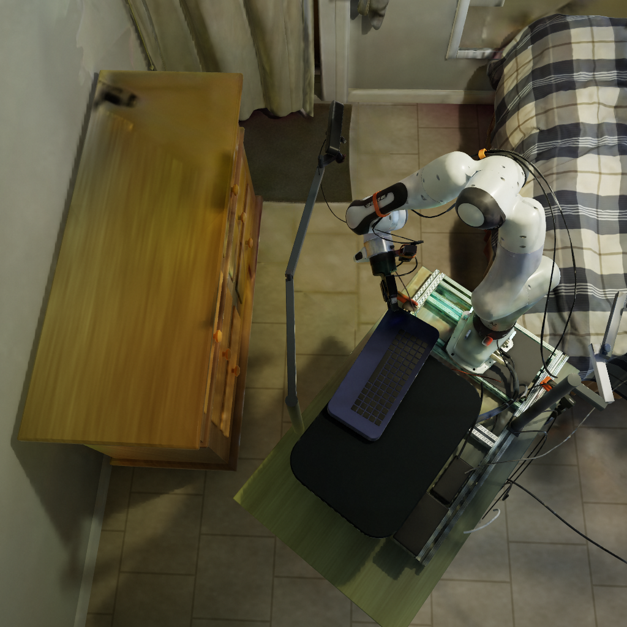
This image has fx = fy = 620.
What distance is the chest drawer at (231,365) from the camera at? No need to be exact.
2.5 metres.
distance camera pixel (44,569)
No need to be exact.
2.1 metres.
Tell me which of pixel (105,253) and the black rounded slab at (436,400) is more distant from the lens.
Pixel (105,253).
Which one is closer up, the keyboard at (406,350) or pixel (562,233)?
The keyboard at (406,350).
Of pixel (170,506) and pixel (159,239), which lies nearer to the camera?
Pixel (159,239).
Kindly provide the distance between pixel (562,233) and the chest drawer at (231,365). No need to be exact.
1.3 metres.
